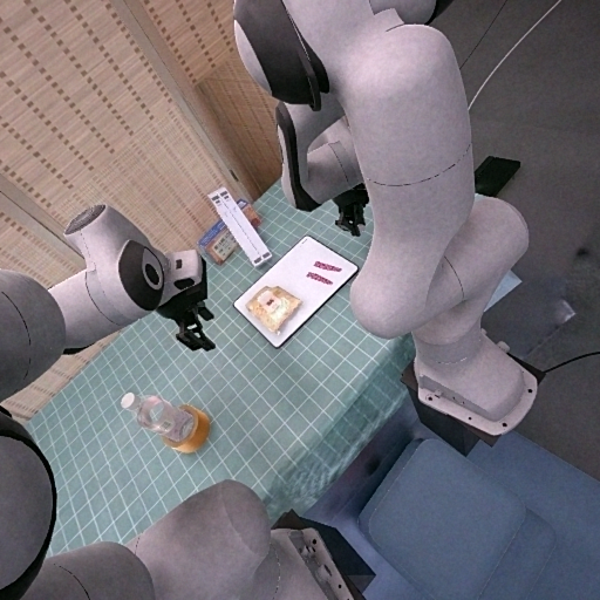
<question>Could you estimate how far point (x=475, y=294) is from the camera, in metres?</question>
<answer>0.528</answer>
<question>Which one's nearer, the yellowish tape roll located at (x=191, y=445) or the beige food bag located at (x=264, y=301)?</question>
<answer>yellowish tape roll</answer>
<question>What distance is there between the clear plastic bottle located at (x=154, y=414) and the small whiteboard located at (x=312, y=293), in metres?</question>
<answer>0.469</answer>
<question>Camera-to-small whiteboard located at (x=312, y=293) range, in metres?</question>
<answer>1.022</answer>
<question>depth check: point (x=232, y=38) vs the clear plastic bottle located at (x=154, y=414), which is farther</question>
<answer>point (x=232, y=38)</answer>
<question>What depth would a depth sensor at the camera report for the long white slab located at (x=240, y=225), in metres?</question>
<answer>1.159</answer>
